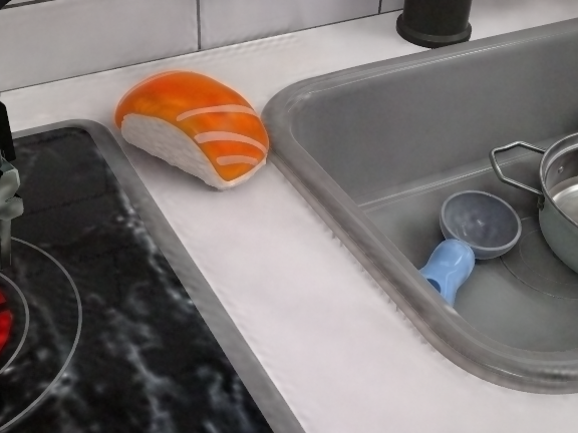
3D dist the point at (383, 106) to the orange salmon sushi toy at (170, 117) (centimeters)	11.7
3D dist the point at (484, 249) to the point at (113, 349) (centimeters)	18.1
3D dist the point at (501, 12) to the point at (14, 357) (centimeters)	30.7
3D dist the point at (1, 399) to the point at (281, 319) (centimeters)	8.2
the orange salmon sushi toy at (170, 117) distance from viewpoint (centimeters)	29.6
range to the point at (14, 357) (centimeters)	23.4
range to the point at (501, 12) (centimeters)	43.0
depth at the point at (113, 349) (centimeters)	23.8
